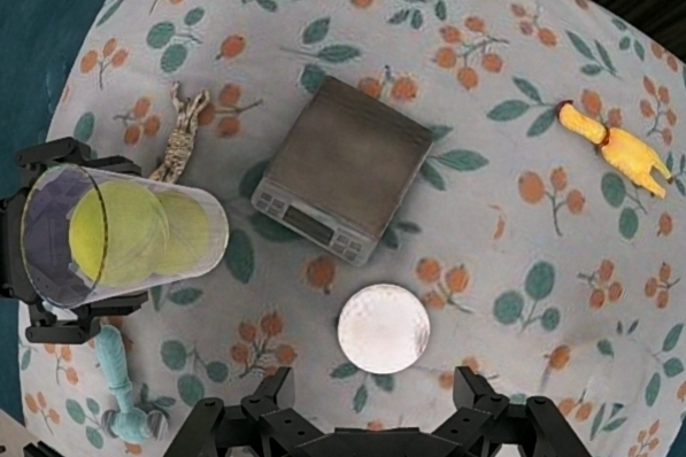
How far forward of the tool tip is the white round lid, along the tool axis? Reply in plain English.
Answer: The white round lid lies ahead of the gripper tips, along the gripper axis, by 0.104 m.
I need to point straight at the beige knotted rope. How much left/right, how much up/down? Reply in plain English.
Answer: Along its own axes, the gripper should go toward the beige knotted rope by 0.172 m left and 0.149 m up.
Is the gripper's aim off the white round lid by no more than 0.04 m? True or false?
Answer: true
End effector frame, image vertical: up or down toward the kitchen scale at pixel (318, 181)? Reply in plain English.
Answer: To face the kitchen scale head-on, the arm should shift in its camera frame up.
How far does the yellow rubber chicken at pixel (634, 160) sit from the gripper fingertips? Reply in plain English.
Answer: The distance separating the yellow rubber chicken from the fingertips is 0.301 m.
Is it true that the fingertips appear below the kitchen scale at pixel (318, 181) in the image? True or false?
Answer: True.
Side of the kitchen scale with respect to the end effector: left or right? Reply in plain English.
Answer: With respect to the fingers, the kitchen scale is located on the left.
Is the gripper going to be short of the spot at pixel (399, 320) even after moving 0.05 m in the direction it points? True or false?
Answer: true
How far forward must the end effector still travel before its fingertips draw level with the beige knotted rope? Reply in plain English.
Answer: Along the tool axis, the beige knotted rope sits beyond the tool tip by 0.098 m.
